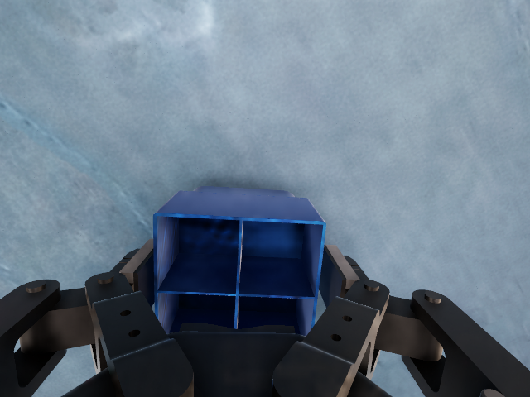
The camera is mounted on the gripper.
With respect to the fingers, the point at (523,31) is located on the right.
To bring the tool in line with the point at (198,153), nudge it left.
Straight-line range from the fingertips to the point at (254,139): six centimetres.
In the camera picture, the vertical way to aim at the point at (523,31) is up.
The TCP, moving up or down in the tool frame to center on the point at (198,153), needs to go five centimetres up.
